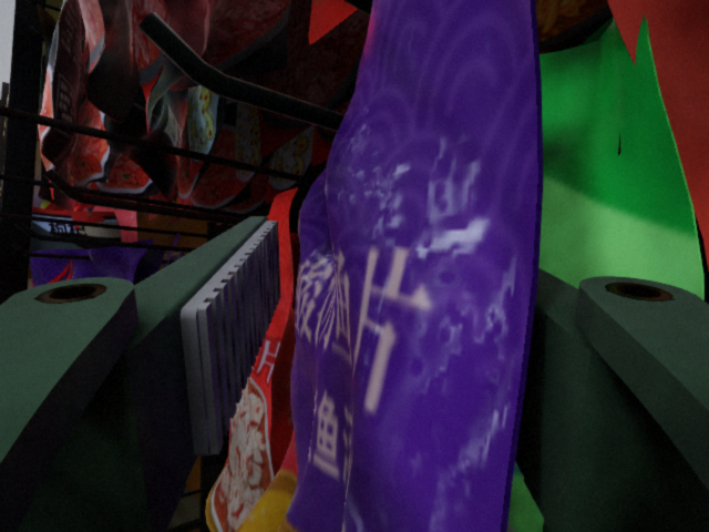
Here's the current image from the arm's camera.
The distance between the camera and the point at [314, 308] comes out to 147 millimetres.
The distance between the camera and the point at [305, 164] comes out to 420 millimetres.
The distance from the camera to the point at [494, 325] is 56 millimetres.
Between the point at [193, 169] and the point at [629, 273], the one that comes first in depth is the point at [629, 273].
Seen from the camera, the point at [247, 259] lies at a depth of 80 millimetres.
